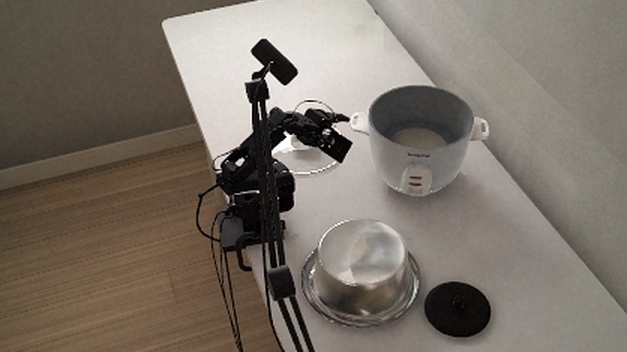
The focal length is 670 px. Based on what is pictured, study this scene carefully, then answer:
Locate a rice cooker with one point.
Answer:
(419, 117)

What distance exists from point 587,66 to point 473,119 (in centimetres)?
27.3

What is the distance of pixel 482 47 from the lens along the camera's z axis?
1.47m

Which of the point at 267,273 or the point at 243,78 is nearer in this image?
the point at 267,273

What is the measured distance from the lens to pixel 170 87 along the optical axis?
2.58m

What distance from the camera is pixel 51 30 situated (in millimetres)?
2282

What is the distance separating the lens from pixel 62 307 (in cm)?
217.7

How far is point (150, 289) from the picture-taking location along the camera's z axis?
2.22m

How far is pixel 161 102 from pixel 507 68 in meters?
1.56

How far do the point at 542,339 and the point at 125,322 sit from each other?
4.570 feet

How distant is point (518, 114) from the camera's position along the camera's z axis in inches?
55.06

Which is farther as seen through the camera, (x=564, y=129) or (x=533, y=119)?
(x=533, y=119)

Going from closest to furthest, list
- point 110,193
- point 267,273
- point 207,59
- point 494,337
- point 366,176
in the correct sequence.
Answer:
point 267,273 < point 494,337 < point 366,176 < point 207,59 < point 110,193

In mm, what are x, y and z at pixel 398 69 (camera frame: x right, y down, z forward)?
(226, -283, 1807)

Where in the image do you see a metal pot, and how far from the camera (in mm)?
[356, 280], 1171 mm

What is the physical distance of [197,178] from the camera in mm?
2605

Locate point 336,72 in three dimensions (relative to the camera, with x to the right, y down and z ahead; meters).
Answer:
(0.062, -0.275, 1.807)

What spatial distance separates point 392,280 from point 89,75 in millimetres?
1657

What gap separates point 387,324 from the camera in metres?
1.22
